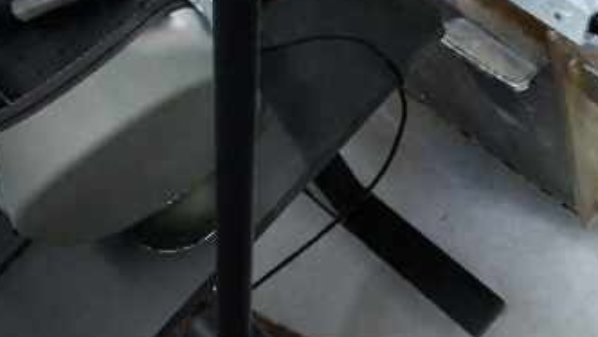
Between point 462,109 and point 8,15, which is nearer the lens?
Point 8,15.
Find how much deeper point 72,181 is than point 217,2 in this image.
313 mm.
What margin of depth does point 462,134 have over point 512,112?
258 mm.
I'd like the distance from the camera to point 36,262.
799 mm.
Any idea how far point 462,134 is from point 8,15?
791 mm.
